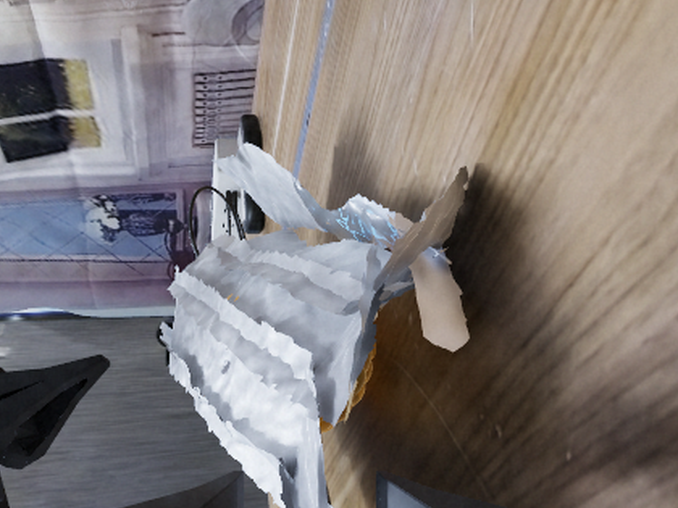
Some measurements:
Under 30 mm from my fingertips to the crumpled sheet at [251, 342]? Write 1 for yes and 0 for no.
0

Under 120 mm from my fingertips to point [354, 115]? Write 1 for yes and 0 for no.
0

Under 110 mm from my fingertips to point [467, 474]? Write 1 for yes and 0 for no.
1

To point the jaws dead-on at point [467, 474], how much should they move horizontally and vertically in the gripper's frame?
right by 57 mm, down by 21 mm

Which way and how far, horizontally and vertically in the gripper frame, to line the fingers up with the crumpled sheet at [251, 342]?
left by 22 mm, up by 18 mm

